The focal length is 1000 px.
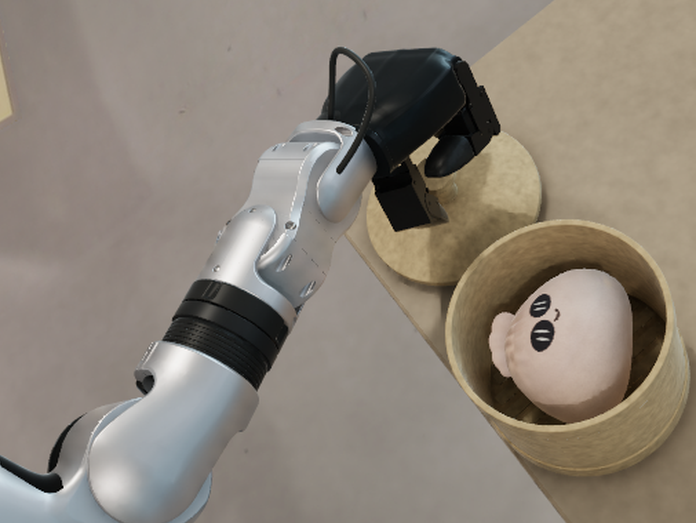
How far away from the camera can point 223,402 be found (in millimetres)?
505

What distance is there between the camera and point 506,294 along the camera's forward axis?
65.0 centimetres

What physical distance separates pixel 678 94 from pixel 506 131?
0.128 m

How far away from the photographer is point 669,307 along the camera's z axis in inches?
21.52

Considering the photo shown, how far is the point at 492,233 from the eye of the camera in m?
0.701

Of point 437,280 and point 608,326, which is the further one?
point 437,280

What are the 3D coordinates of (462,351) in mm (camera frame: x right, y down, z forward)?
(70, 55, 608)

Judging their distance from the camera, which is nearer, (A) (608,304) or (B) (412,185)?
(A) (608,304)

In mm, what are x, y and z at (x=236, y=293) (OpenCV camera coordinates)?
(-59, 17, 525)

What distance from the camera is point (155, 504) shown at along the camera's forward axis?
1.576ft

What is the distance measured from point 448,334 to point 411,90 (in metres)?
0.147

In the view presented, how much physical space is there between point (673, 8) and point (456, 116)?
0.783ft

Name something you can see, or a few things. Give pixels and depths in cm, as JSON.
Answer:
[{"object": "toy dumpling", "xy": [589, 359], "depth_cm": 56.2}]

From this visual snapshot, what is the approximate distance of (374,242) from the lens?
74.2cm

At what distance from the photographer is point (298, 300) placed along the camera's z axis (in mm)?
559

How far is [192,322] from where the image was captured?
1.711 feet

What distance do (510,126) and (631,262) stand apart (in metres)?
0.195

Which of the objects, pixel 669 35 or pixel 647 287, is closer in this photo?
pixel 647 287
